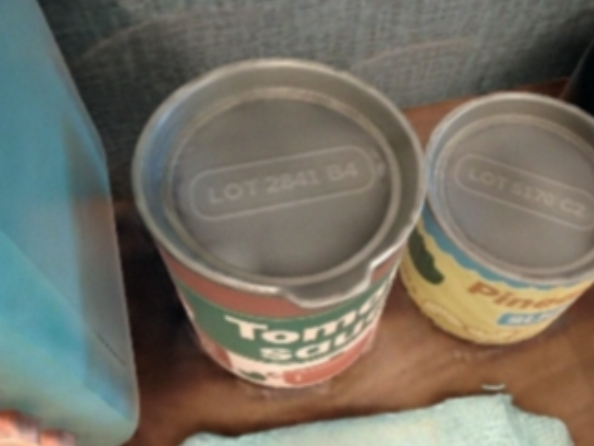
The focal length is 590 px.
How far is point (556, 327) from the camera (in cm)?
21.4
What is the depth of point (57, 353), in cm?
10.1
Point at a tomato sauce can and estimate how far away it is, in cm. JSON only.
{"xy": [272, 210], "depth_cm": 13.9}
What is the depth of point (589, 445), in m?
0.195
